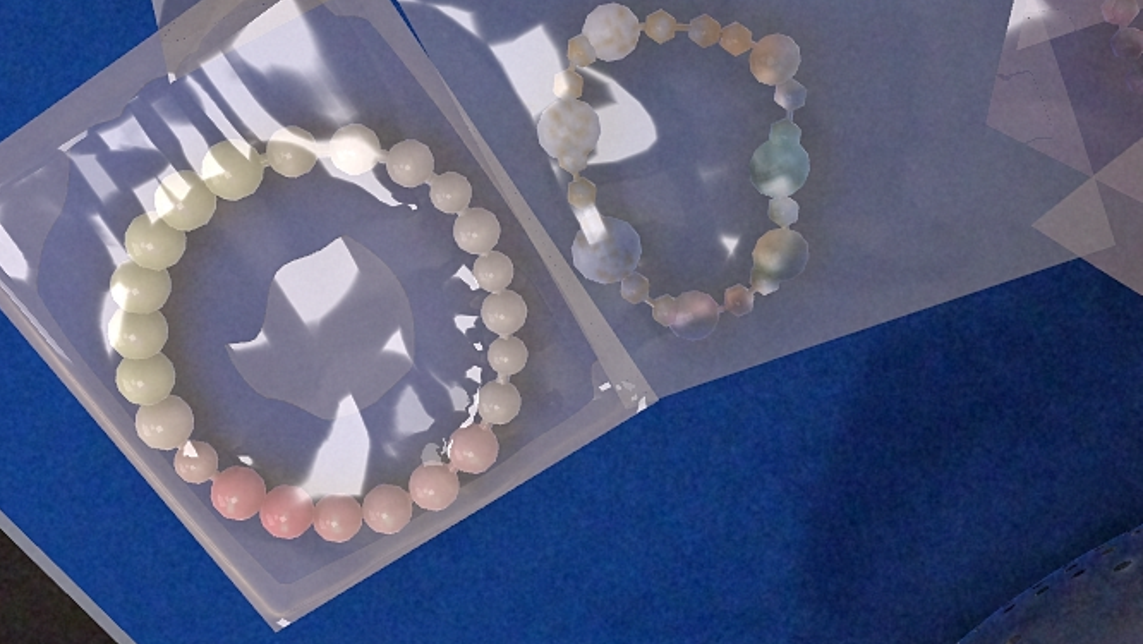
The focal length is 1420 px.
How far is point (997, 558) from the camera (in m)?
0.24
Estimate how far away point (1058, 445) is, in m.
0.23
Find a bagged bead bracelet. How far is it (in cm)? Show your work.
Pixel: (635, 54)
Endpoints: (513, 189), (1007, 24)
Span in the image = √((1007 − 513)² + (189 − 24)²) = 521 px
True span ≈ 7.4 cm
Distance from the camera = focal length × true span ÷ span in the image = 1420 × 7.4 ÷ 521 = 20.2 cm
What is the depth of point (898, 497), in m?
0.23
